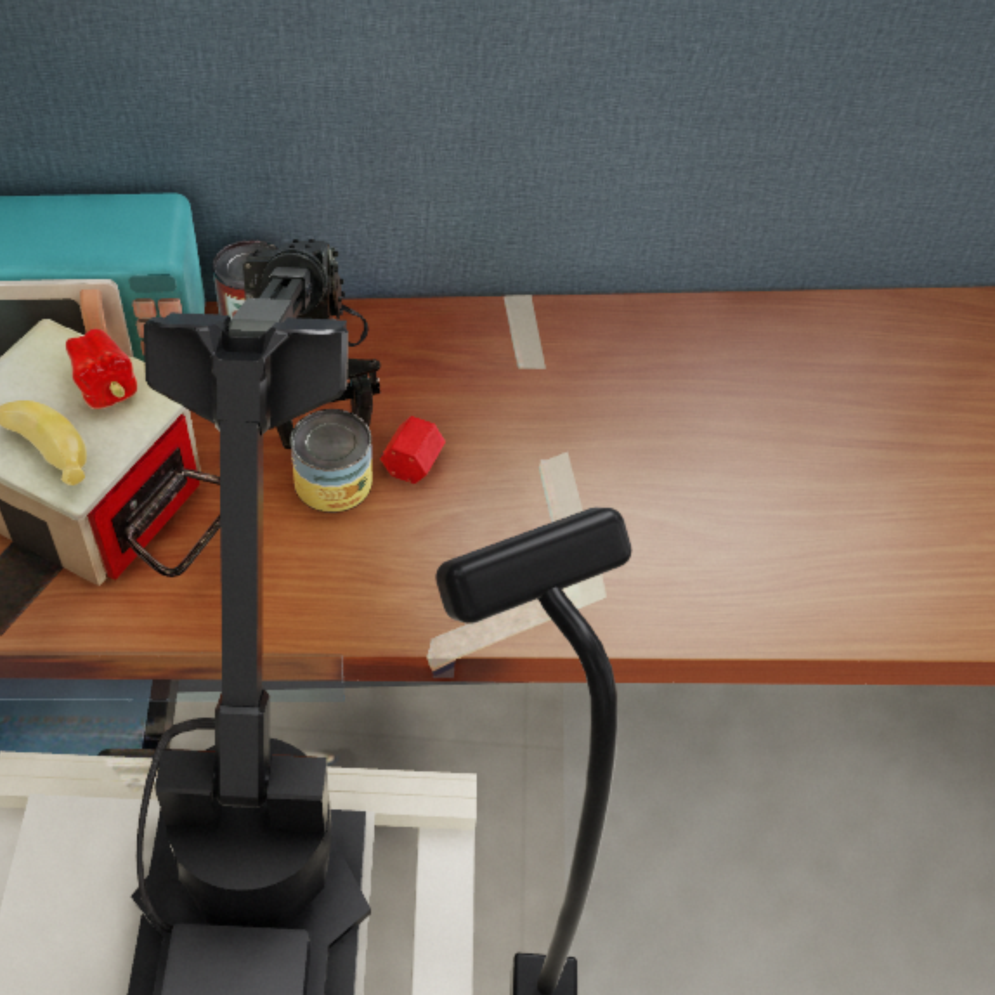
Check whether the width of the red bell pepper is under 2 cm. Format: JSON Answer: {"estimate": false}
How far is it from the yellow banana at [71, 449] over to the red bell pepper at [101, 356] (cm)? Format: JSON Answer: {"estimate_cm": 8.5}
The yellow banana — depth (cm)? Format: JSON Answer: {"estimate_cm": 89.0}
